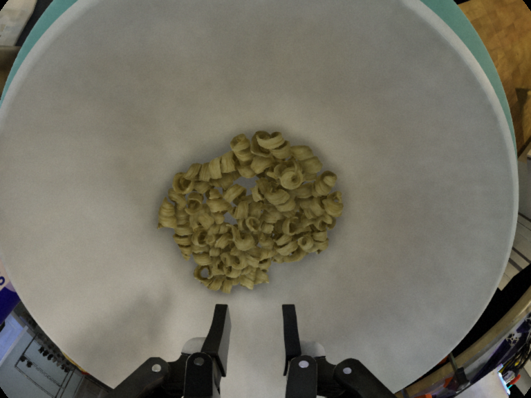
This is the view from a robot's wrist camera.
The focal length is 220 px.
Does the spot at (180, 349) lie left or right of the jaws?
Left.
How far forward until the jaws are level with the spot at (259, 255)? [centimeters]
Approximately 8.9cm.
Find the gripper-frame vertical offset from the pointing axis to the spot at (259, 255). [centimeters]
Down by 1.1cm.
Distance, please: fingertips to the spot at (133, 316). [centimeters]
Approximately 12.4cm.
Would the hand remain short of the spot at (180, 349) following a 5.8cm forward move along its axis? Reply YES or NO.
NO.
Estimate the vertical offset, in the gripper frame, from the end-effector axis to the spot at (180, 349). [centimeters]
Down by 9.0cm.
